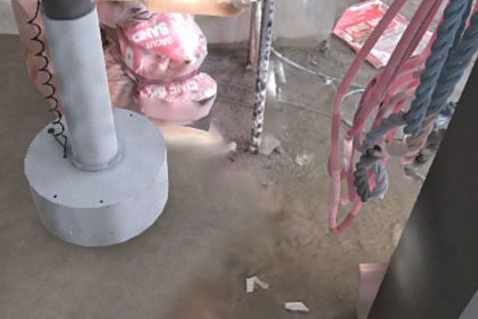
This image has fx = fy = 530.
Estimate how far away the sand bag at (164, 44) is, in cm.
237.9
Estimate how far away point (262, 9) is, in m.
1.83
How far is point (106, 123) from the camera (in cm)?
178.2
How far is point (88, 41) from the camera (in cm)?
154.7
